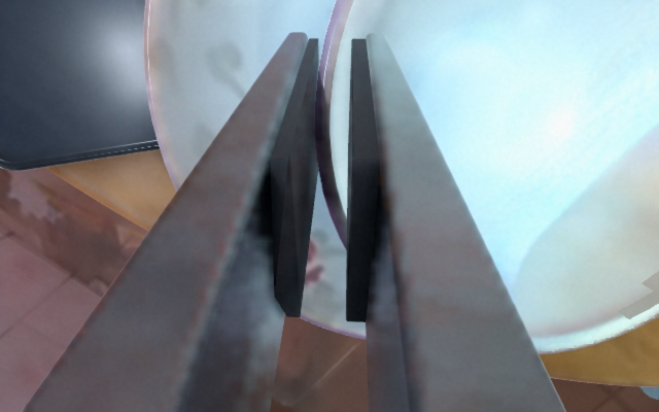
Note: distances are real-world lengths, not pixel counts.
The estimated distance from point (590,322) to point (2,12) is 204 millimetres.
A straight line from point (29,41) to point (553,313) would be 188 millimetres long.
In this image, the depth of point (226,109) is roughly 143 millimetres.
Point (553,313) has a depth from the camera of 110 millimetres.
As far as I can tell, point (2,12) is 130 millimetres from the camera.
